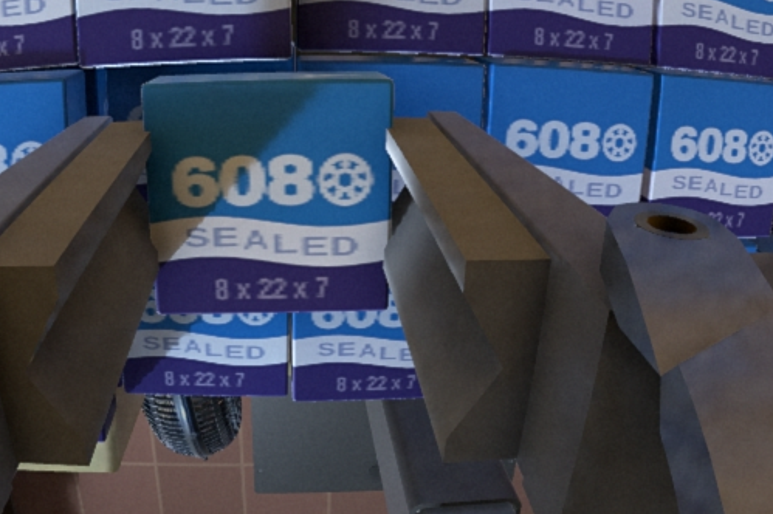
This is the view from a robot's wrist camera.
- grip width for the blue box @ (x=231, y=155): 0.04 m
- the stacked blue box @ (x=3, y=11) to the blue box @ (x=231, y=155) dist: 0.05 m
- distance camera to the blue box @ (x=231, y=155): 0.10 m
